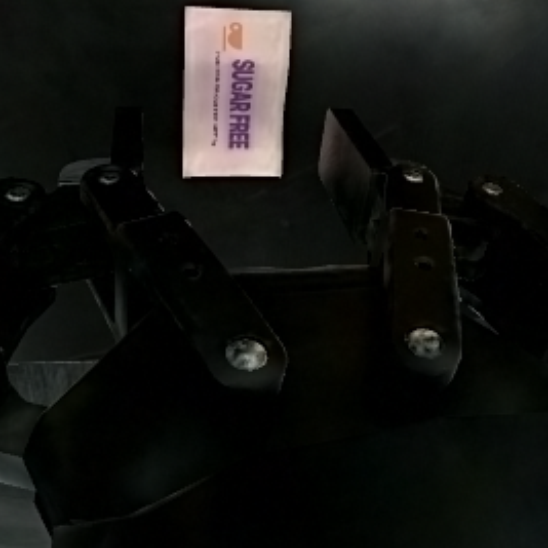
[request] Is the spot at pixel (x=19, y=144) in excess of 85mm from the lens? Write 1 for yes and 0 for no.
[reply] 1
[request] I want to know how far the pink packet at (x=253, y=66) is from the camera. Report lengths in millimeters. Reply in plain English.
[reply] That's 192mm.
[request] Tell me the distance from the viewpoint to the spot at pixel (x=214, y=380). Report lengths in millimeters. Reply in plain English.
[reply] Roughly 78mm.
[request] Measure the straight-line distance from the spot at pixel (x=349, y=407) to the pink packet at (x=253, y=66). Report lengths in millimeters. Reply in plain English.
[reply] Around 139mm.
